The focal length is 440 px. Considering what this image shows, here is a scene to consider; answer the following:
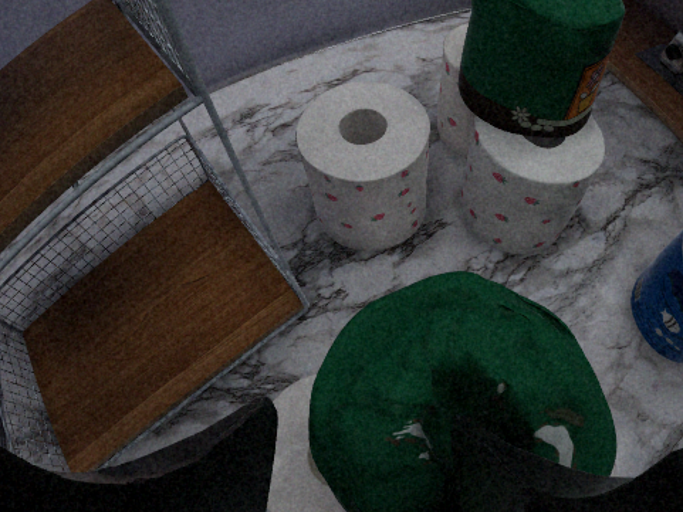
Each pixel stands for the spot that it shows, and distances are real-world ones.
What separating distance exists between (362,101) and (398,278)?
16.2 centimetres

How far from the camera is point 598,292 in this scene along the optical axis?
1.194 ft

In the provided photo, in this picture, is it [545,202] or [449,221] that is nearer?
[545,202]

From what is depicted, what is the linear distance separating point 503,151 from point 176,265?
1.052ft

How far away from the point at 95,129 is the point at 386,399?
0.553 feet

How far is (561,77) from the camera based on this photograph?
0.25 metres

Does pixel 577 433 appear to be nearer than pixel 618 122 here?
Yes

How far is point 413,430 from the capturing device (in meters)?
0.14

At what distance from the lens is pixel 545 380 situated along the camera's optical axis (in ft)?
0.44

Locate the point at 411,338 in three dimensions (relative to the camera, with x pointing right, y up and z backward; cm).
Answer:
(2.4, -2.8, -14.5)

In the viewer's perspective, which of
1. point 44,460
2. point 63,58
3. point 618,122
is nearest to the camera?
point 63,58

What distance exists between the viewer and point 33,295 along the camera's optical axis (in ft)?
1.47

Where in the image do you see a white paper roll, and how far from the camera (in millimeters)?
[371,179], 312 millimeters

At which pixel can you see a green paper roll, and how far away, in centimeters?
(516,57), 25.9 centimeters

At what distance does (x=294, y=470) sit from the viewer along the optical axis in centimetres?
23.8

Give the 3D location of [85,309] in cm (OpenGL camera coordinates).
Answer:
(-27.5, -5.4, -41.0)

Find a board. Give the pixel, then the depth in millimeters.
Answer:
(658, 51), 496 millimeters

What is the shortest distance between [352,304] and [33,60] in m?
0.33

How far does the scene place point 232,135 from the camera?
0.51 meters

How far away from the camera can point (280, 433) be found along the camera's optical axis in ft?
0.82

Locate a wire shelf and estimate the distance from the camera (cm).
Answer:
(36, 117), 19.1 cm
